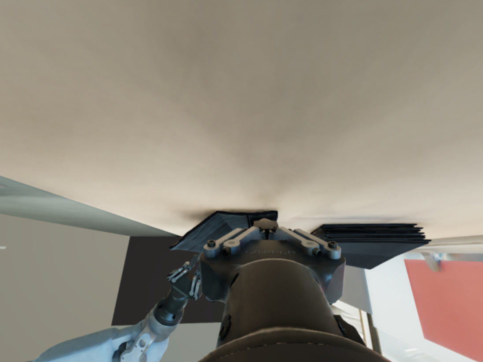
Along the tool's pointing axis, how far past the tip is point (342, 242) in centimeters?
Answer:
10 cm.
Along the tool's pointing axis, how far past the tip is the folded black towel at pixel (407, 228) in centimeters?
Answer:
10 cm.
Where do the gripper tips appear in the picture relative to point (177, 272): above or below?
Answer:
Above.
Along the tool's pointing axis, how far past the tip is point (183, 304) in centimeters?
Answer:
16 cm.
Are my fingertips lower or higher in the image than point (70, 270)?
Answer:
Higher.
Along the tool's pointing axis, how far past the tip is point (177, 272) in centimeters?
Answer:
16 cm.
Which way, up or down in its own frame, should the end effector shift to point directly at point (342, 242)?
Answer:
Down.
